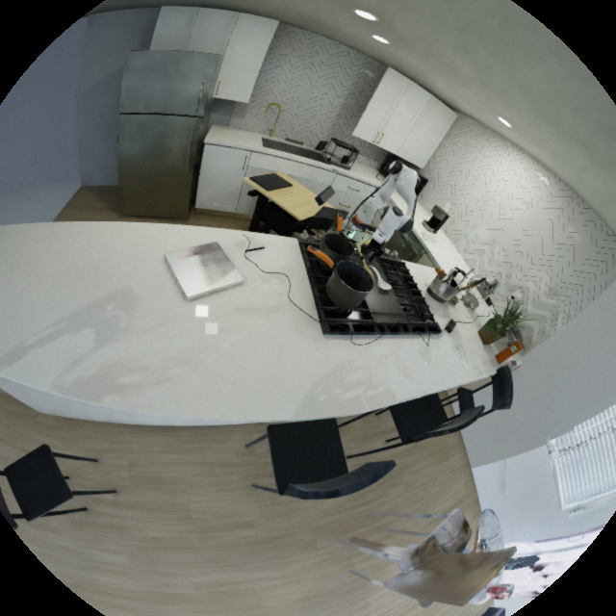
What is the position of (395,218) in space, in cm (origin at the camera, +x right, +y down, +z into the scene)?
(42.5, -43.4, 113.9)

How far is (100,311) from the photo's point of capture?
2.299ft

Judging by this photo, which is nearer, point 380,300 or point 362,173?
point 380,300

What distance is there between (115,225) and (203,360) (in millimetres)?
833

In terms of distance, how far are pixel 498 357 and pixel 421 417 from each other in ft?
2.616

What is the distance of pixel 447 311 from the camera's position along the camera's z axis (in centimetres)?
151.9

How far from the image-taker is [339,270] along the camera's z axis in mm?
1153

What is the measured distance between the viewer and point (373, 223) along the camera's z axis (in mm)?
2767

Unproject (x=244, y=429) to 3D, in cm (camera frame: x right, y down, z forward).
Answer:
(-41.2, 79.5, 149.6)

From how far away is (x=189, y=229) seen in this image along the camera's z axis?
1095 mm

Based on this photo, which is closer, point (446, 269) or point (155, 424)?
point (155, 424)

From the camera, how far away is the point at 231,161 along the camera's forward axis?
209.5 cm

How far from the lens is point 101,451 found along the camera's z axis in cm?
100.9

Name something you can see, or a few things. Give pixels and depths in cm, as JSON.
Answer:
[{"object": "silver square slab", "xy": [204, 260], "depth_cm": 99.9}, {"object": "potted plant", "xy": [496, 325], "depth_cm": 139.1}, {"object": "black stovetop grate", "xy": [317, 244], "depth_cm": 132.9}, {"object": "flat black panel", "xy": [274, 179], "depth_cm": 208.3}, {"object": "black chair", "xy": [313, 451], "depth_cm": 95.3}, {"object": "large dark pot", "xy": [351, 281], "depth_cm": 120.2}]

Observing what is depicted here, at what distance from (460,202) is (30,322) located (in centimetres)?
343.3

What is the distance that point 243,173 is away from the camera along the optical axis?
7.312 ft

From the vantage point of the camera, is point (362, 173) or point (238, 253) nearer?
point (238, 253)

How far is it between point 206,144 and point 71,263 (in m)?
1.747
